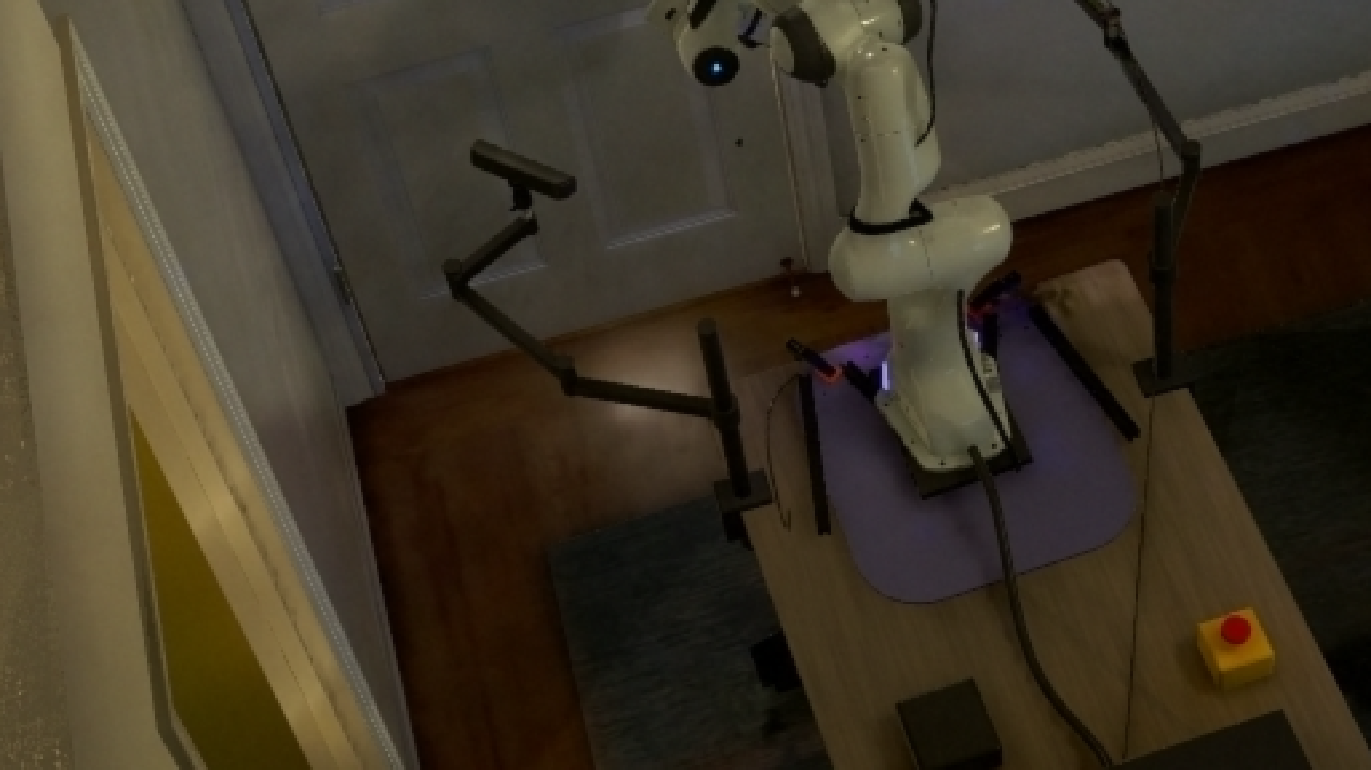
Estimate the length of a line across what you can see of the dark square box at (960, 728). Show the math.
Real size ≈ 11.7 cm
Edge pixels: (909, 746), (990, 719)
Apparent size = √((990 - 909)² + (746 - 719)²) = 85 px
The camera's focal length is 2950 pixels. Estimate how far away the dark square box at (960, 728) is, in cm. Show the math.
Distance from the camera = focal length × real size / apparent size = 2950 × 11.7 / 85 = 406.1 cm
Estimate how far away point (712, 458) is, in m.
5.257
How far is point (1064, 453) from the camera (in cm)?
428.4
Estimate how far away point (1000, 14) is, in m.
5.069
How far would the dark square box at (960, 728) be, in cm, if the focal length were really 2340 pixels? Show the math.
Distance from the camera = focal length × real size / apparent size = 2340 × 11.7 / 85 = 322.1 cm
